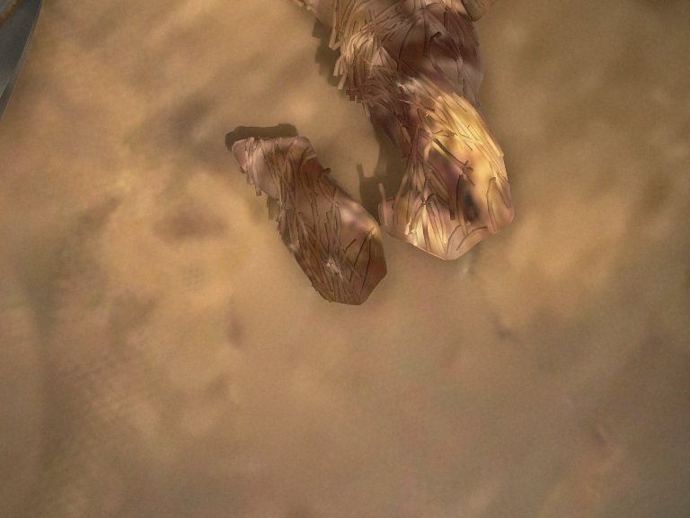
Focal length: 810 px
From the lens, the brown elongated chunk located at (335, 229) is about 17.3 cm away.
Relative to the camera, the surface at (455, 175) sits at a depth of 17.4 cm.
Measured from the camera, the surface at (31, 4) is 17.4 cm away.
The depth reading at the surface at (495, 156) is 17.8 cm.
